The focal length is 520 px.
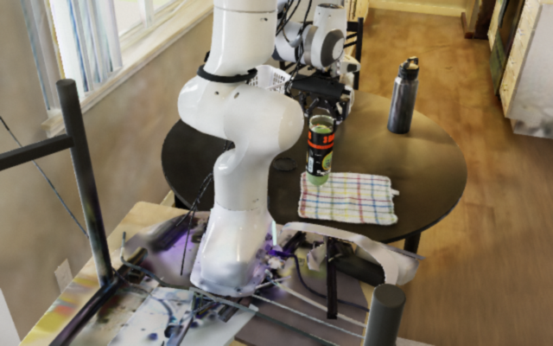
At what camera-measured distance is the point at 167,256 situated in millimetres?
1180

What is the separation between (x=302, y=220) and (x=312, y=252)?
40.0 cm

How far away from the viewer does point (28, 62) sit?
5.068 ft

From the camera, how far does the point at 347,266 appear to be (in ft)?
3.696

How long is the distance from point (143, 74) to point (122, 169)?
42.2cm

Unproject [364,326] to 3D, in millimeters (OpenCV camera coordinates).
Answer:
(174, 304, 1027)

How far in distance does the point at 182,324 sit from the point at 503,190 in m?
2.498

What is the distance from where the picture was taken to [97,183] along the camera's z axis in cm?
202.9

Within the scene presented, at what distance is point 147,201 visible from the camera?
249.3 centimetres

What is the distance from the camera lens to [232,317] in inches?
40.76

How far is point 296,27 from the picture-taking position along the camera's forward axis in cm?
125.1

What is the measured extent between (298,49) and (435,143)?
86.3cm

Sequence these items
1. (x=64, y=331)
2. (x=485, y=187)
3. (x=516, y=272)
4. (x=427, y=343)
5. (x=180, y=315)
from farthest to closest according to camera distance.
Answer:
(x=485, y=187) > (x=516, y=272) > (x=427, y=343) > (x=180, y=315) > (x=64, y=331)

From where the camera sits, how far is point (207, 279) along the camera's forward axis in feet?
3.486

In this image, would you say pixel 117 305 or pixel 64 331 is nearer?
pixel 64 331

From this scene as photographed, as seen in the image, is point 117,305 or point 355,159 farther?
point 355,159

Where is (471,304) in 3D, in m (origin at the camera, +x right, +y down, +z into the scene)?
(0.850, 0.575, 2.261)
